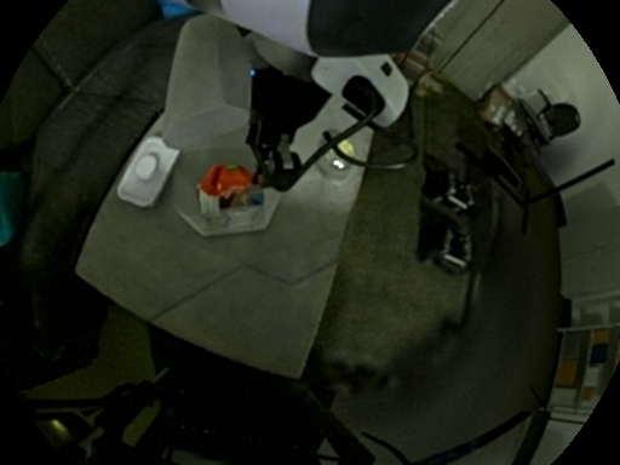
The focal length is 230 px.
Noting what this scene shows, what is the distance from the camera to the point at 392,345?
0.919m

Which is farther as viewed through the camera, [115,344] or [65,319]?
[115,344]

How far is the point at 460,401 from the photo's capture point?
36.35 inches

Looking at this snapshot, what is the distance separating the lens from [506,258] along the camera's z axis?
1307mm

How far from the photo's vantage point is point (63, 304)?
33.6cm

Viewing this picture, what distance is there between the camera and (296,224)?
1.574ft

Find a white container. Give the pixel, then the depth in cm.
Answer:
(154, 159), 38.6 cm

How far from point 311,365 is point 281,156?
0.858 m

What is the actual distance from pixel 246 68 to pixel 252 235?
35.7cm

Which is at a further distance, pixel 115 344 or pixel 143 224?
pixel 115 344

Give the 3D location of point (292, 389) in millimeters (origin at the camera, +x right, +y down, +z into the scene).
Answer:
(-70, 623, 770)

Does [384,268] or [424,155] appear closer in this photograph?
[384,268]

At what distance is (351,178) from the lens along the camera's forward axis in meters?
0.546

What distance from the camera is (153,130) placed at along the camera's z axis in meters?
0.448

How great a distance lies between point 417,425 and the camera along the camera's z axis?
83.0 cm

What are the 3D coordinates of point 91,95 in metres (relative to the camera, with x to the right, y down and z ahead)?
(-0.848, -0.533, 0.487)

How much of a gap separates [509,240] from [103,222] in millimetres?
2292

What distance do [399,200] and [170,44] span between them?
131.8 cm

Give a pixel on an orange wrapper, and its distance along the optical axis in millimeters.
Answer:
[239, 177], 360 millimeters
